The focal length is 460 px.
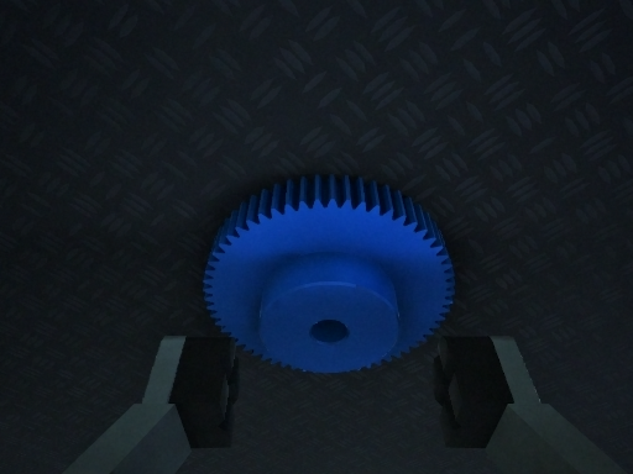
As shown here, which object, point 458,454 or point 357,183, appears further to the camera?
point 458,454

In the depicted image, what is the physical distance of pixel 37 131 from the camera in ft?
0.326

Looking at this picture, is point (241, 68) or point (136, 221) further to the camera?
point (136, 221)

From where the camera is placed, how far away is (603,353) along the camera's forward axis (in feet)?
0.485

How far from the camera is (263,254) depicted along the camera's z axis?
0.353 ft

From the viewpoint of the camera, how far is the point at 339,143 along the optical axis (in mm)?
101

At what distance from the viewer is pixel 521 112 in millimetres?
96

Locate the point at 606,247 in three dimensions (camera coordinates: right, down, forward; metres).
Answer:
(0.074, 0.003, 0.119)

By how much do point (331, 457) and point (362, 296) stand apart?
0.122 m

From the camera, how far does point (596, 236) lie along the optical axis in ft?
0.384

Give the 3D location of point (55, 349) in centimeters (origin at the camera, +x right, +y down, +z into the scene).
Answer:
(-8.4, 3.6, 14.8)

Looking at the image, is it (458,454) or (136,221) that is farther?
(458,454)

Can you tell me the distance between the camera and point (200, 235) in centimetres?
11.7

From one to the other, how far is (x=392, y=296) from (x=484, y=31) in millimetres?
58

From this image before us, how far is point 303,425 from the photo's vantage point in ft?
0.583

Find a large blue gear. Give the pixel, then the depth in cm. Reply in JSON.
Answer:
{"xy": [350, 254], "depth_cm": 10.7}

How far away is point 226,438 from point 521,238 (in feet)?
0.276

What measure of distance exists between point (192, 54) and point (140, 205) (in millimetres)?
40
